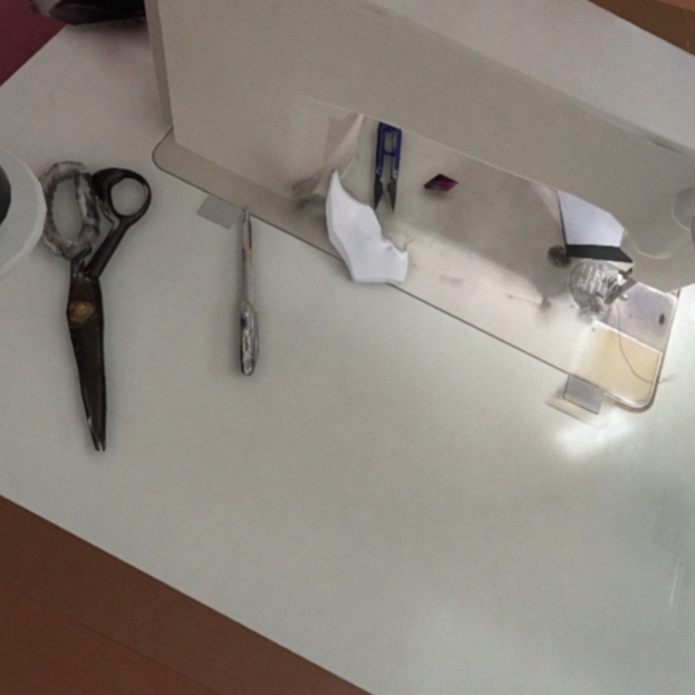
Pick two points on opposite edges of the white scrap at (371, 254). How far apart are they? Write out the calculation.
Real span ≈ 9.1 cm
Edge pixels: (327, 202), (395, 283)
Span in the image = √((395 − 327)² + (283 − 202)²) = 106 px
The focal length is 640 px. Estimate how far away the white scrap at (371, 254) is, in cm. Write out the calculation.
Depth = focal length × real span / span in the image = 640 × 9.1 / 106 = 54.9 cm
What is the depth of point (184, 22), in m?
0.44
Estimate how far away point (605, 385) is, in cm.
53.9
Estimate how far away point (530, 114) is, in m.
0.38
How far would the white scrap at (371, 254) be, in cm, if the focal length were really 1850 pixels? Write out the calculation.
Depth = focal length × real span / span in the image = 1850 × 9.1 / 106 = 158.8 cm
